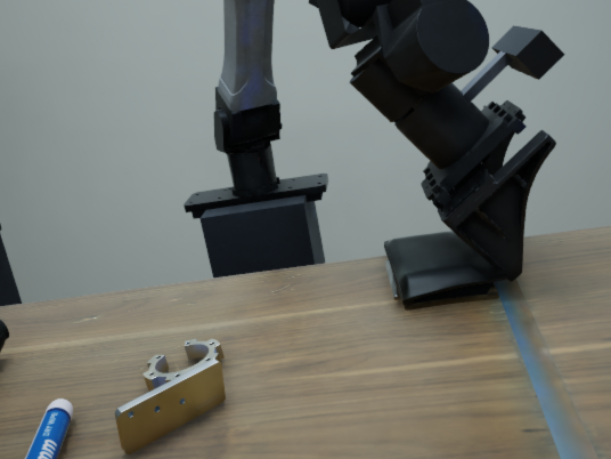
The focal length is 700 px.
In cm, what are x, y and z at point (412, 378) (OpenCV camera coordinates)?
(7.0, 9.7, 46.1)

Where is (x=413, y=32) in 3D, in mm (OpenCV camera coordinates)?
(73, -133, 473)

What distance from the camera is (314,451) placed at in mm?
405

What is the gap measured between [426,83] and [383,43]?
0.145 ft

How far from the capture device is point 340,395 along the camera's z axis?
45.6cm

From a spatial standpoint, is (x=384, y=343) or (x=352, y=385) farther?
(x=384, y=343)

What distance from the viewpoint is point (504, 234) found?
1.814ft

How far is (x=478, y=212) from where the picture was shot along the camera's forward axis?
53.5 centimetres

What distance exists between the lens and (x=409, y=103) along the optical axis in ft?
1.782

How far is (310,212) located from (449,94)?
1.484ft

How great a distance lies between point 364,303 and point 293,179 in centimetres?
44.2

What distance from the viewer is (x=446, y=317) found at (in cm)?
53.3

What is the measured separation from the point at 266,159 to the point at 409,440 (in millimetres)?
602

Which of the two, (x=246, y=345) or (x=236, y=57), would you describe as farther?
(x=236, y=57)

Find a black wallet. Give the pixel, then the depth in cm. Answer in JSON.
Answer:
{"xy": [449, 260], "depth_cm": 57.9}

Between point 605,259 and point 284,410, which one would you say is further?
point 605,259

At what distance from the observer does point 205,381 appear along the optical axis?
45.7 centimetres

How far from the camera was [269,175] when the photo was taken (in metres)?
0.958
